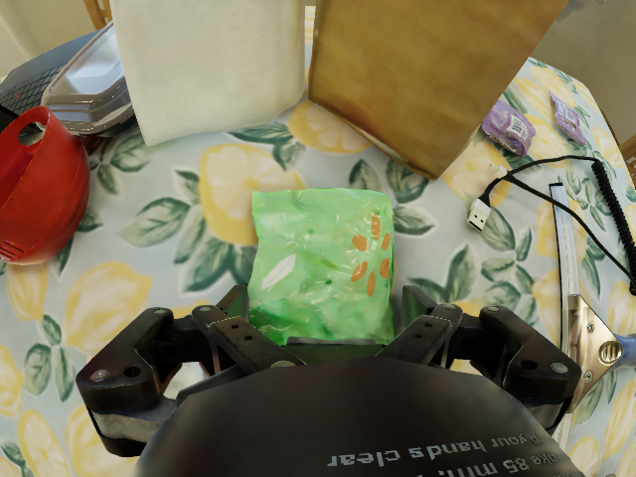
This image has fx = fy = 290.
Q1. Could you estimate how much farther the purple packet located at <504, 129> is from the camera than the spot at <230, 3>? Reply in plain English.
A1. Along the optical axis, the purple packet located at <504, 129> is offset behind the spot at <230, 3> by 106 millimeters.

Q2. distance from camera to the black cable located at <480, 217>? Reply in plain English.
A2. The black cable located at <480, 217> sits 181 millimeters from the camera.

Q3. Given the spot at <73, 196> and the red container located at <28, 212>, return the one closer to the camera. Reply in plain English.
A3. Of the two, the spot at <73, 196> and the red container located at <28, 212>, the one nearest the camera is the red container located at <28, 212>.

